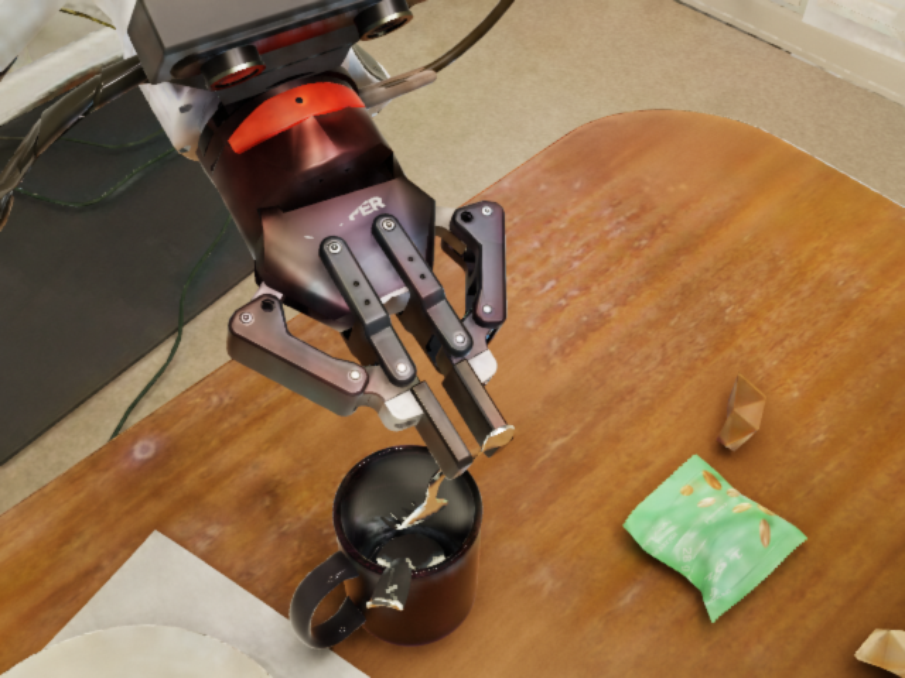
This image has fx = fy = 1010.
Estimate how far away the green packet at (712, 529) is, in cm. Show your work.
True size ≈ 8.8 cm
Endpoints: (666, 479), (760, 581)
Apparent size = √((760 − 666)² + (581 − 479)²) = 139 px
Distance = focal length × true size / apparent size = 1010 × 8.8 / 139 = 63.9 cm
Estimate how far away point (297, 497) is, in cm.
66.5
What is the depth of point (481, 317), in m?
0.414
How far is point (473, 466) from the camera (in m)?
0.680
